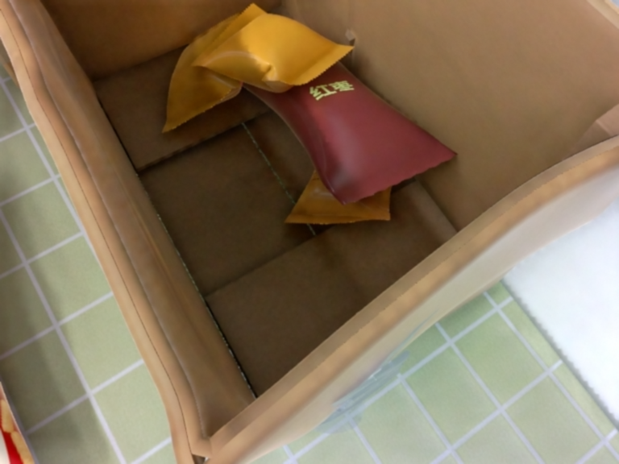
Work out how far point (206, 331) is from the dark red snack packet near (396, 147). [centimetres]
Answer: 14.7
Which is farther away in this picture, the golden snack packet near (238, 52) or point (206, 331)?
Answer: golden snack packet near (238, 52)
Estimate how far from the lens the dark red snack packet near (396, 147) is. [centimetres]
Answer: 28.8
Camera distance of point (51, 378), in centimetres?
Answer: 29.1
